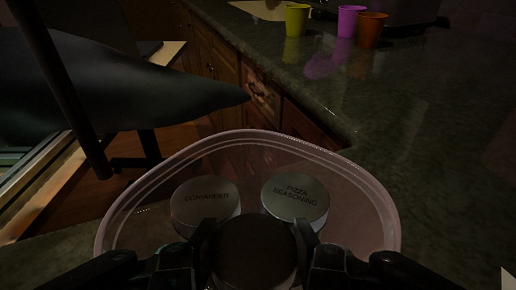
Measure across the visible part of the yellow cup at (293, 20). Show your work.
Real size ≈ 7.0 cm
Opposite edges: (285, 20), (307, 20)
Size in the image = 307 - 285 = 22 px
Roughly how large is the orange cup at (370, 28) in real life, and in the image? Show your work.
Real size ≈ 10.7 cm
Opposite edges: (368, 48), (372, 12)
Size in the image = √((372 - 368)² + (48 - 12)²) = 36 px
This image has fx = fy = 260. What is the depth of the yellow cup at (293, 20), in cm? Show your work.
Distance from the camera = focal length · real size / size in the image = 260 · 7.0 / 22 = 82.7 cm
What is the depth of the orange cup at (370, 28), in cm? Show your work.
Distance from the camera = focal length · real size / size in the image = 260 · 10.7 / 36 = 77.3 cm
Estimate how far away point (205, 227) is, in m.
0.123
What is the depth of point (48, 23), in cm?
87.8
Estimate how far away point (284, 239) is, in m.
0.130
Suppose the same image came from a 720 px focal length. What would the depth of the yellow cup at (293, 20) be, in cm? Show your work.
Distance from the camera = focal length · real size / size in the image = 720 · 7.0 / 22 = 229.1 cm
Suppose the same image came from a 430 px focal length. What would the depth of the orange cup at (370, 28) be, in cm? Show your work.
Distance from the camera = focal length · real size / size in the image = 430 · 10.7 / 36 = 127.8 cm
